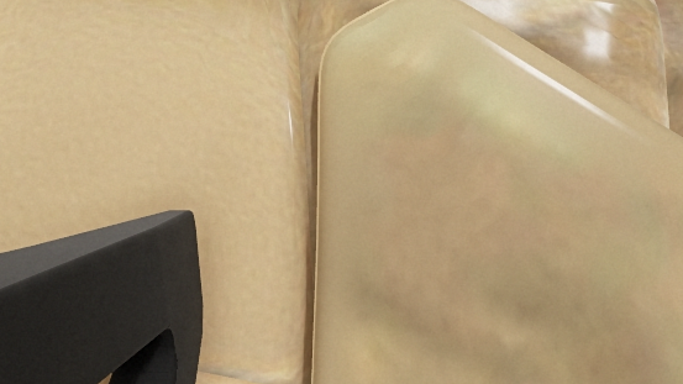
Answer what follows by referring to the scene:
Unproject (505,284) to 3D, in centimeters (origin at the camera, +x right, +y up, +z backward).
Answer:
(1.7, -1.0, -10.0)

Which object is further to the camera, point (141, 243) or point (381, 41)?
point (381, 41)

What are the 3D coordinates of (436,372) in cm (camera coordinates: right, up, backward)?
(1.0, -1.9, -10.0)

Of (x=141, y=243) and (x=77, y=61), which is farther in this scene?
(x=77, y=61)

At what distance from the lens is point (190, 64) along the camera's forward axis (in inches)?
4.50

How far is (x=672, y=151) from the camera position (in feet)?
0.325

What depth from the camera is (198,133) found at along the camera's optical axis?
0.372 feet

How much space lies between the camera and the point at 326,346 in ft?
0.335

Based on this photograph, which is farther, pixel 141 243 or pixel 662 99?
pixel 662 99

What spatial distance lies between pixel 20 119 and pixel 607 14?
7.0cm

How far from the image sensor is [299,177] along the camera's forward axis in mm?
113

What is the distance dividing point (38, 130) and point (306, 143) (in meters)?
0.031

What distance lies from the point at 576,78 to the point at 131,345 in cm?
5.3

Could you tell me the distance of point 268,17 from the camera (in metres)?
0.115

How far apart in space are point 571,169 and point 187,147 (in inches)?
1.74

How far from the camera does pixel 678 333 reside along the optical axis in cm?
9.9

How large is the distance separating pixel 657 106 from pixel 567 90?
2.0 cm

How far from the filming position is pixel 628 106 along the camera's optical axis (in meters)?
0.101

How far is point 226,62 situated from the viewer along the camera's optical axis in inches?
4.50

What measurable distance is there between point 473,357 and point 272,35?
0.146ft

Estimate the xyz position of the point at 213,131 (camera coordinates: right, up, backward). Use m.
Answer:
(-0.015, 0.007, -0.113)
